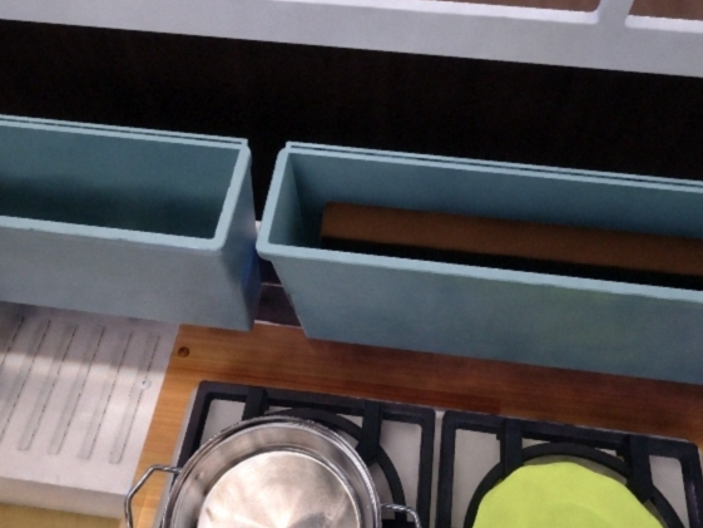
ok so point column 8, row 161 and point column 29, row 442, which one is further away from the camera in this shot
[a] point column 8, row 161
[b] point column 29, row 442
[b] point column 29, row 442
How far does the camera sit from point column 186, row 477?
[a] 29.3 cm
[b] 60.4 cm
[a] 29.3 cm
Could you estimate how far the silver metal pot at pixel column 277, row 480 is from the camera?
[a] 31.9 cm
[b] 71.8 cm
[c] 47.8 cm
[a] 31.9 cm
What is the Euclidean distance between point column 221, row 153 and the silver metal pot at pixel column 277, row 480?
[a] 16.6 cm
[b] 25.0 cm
[a] 16.6 cm
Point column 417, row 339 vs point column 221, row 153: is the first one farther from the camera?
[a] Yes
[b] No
[a] Yes
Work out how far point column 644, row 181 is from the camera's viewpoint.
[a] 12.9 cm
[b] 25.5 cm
[b] 25.5 cm
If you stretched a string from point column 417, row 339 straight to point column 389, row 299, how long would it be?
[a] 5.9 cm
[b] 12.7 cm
[a] 5.9 cm
